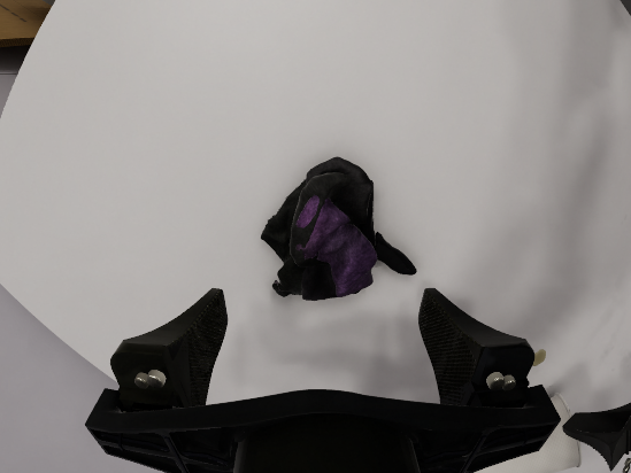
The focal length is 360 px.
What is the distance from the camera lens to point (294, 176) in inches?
8.95

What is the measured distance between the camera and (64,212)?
23.6 cm

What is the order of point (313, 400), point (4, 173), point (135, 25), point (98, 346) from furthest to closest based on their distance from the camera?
point (98, 346), point (4, 173), point (135, 25), point (313, 400)

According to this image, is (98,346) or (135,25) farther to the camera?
(98,346)

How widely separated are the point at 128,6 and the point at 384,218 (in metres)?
0.235

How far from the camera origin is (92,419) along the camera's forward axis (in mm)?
92

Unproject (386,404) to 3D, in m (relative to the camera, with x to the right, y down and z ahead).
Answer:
(0.020, 0.047, 0.090)

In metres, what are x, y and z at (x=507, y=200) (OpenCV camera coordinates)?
(0.139, -0.026, 0.230)

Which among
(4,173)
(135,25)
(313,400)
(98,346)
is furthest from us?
(98,346)

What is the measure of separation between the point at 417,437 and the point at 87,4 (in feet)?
1.038

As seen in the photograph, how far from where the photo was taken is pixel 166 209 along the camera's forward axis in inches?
9.26

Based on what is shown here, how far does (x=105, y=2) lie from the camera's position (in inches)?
7.19

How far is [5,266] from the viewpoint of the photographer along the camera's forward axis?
0.254m

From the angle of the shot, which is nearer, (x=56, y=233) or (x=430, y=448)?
(x=430, y=448)

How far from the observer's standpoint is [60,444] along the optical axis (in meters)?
0.204

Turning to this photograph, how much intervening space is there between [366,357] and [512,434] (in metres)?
0.184

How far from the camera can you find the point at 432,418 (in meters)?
0.087

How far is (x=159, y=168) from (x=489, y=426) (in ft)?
0.772

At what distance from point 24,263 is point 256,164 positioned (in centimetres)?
24.5

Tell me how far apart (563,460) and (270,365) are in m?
0.299

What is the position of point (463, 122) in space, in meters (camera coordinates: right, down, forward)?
(0.098, -0.076, 0.213)

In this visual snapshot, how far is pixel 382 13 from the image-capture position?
19.0cm

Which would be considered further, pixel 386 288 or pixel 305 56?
pixel 386 288
